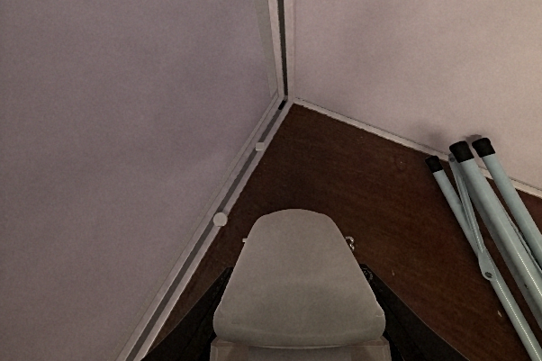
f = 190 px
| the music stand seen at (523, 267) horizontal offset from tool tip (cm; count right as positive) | 22.4 |
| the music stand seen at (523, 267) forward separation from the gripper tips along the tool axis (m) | 0.067 |
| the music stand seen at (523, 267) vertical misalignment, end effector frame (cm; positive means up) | -8.3 |
